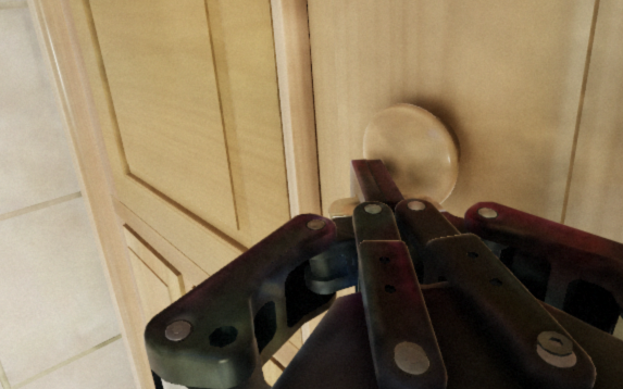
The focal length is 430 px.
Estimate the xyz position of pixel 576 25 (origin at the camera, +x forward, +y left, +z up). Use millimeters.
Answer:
(128, -77, 49)

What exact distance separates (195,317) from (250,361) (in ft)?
0.049

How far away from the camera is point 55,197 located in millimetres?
708

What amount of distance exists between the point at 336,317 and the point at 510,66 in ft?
0.345

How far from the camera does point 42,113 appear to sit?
66.0cm

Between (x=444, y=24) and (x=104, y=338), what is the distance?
88.6 centimetres

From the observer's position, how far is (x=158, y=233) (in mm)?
539

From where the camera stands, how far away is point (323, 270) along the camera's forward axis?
0.125 meters

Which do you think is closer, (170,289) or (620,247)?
(620,247)

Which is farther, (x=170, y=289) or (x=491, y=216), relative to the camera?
(x=170, y=289)

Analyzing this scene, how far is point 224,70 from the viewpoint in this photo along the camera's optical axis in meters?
0.307

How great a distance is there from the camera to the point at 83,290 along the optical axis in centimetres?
78.4

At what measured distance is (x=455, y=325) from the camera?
0.298 feet

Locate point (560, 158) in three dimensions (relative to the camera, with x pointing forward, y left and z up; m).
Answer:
(0.145, -0.080, 0.012)

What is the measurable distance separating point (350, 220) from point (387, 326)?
0.181 feet

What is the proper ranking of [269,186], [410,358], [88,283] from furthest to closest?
[88,283], [269,186], [410,358]

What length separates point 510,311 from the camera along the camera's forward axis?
8.6cm

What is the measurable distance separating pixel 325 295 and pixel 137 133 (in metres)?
0.416

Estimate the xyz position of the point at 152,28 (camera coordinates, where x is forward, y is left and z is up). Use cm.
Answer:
(36.5, 13.9, 14.5)

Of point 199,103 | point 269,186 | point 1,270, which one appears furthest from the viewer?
point 1,270

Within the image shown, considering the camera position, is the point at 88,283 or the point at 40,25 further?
the point at 88,283

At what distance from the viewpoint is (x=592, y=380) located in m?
0.074

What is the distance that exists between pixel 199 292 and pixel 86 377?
0.909 metres
